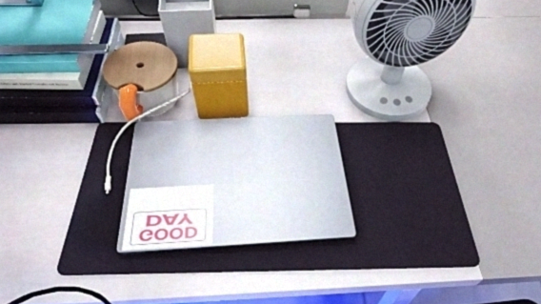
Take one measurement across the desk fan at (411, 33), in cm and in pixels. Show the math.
Actual size: about 17.4 cm
Edges: (351, 2), (445, 51)
Size in the image = sqrt((445 - 351)^2 + (51 - 2)^2) = 106 px
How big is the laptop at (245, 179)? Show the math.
Actual size: about 33.8 cm
Edges: (125, 188), (344, 173)
Size in the image = sqrt((344 - 125)^2 + (188 - 173)^2) = 220 px
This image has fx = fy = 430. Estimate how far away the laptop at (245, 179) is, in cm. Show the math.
Distance from the camera = focal length * actual size / size in the image = 430 * 33.8 / 220 = 66.1 cm
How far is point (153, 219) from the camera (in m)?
0.619
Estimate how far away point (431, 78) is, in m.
0.836
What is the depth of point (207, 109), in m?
0.726
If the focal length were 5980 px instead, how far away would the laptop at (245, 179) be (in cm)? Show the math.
Distance from the camera = focal length * actual size / size in the image = 5980 * 33.8 / 220 = 918.7 cm
